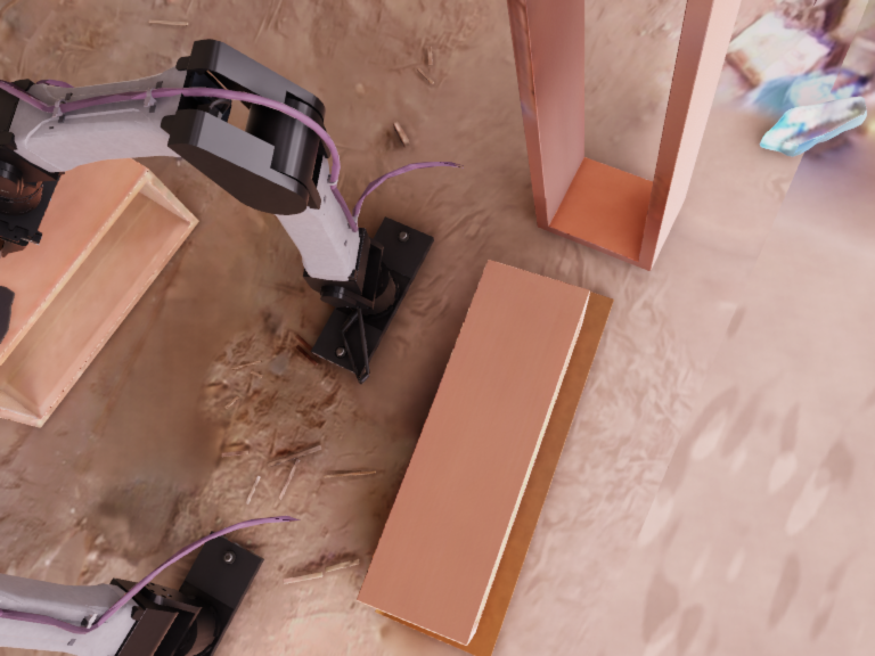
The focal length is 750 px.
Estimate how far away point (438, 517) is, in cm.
75.6
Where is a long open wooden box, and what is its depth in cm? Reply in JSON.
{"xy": [598, 193], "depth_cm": 96.7}
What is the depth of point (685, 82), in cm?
57.3
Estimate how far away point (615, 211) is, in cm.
95.6
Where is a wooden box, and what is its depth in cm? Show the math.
Position in the image: (492, 400)
Edges: (412, 624), (546, 276)
Apparent size = sqrt((546 - 412)^2 + (624 - 276)^2) = 373 px
Actual size ≈ 38.1 cm
Distance = focal length * actual size / apparent size = 750 * 38.1 / 373 = 76.6 cm
